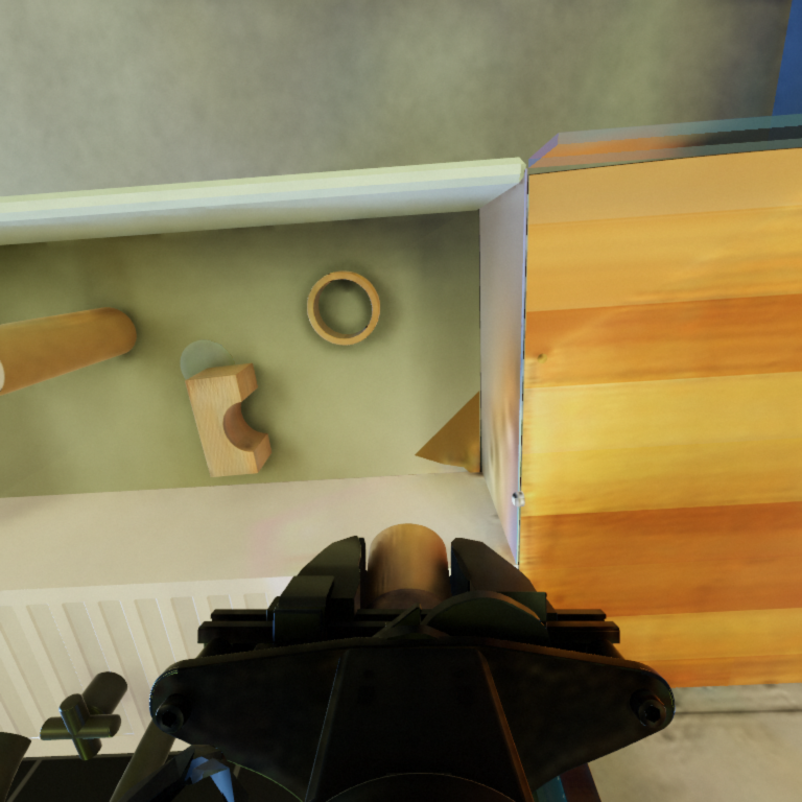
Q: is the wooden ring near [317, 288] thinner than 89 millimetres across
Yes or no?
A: Yes
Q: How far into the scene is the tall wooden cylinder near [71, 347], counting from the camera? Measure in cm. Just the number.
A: 20.6
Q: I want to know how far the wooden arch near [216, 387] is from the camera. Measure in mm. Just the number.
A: 237
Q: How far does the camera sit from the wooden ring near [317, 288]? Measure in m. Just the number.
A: 0.232
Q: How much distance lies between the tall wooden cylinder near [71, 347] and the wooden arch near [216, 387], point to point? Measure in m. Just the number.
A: 0.067
